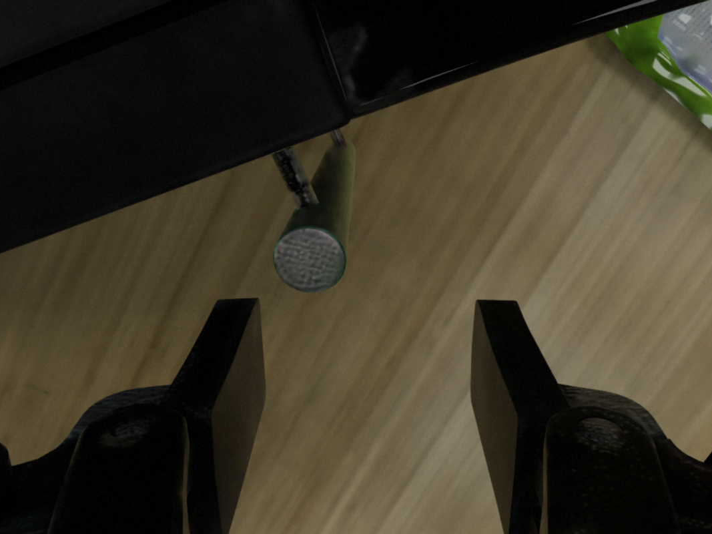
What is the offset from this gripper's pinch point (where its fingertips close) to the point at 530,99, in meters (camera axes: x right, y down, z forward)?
(0.095, -0.108, 0.229)

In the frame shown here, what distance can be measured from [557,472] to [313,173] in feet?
1.015

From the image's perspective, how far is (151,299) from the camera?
0.384 metres

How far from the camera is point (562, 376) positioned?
1.299 ft

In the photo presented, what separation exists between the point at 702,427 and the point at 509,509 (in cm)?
38.7

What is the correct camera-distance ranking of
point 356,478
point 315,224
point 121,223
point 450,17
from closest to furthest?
point 450,17 → point 315,224 → point 121,223 → point 356,478

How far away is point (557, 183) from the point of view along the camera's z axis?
36.2cm

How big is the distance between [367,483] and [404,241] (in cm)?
16.7

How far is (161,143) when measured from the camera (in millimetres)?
104

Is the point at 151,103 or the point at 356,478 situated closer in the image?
the point at 151,103

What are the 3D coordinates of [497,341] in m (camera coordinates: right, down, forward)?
(0.022, 0.011, 0.097)

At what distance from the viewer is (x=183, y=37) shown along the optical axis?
10.0cm

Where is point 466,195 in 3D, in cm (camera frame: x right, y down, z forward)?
(6.4, -4.1, 36.4)

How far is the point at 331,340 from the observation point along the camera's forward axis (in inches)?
15.36

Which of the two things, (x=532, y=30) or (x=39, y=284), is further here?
(x=39, y=284)

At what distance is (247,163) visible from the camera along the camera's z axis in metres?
0.360

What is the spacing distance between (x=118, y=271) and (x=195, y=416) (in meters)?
0.323

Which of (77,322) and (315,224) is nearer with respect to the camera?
(315,224)

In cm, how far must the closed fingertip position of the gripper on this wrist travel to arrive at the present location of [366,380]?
28.4

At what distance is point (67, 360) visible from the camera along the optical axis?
39.5 cm

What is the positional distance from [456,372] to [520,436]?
322mm

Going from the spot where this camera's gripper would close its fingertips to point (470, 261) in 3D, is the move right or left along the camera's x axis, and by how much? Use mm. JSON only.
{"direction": "right", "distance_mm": 67}

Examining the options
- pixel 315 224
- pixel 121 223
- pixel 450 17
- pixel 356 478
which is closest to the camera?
pixel 450 17

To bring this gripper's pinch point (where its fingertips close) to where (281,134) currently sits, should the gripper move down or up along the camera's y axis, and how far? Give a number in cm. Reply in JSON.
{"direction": "up", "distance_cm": 3.7}

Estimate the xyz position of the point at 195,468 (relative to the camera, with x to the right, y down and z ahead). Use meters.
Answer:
(-0.021, 0.026, 0.082)

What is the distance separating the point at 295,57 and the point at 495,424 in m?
0.064

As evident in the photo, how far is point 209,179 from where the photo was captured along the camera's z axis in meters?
0.363
